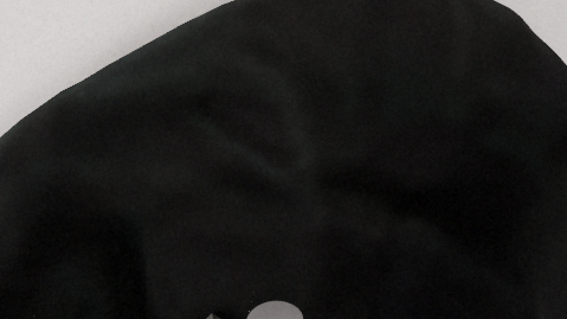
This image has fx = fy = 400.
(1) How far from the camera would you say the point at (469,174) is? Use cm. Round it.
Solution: That's 13 cm.
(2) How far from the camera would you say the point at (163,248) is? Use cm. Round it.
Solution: That's 13 cm.
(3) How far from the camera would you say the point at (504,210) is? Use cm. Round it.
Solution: That's 13 cm.
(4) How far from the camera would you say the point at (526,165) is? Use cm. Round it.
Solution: That's 11 cm.
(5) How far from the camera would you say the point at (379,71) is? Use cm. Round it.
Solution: That's 10 cm.
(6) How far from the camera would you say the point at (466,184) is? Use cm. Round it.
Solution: That's 13 cm.
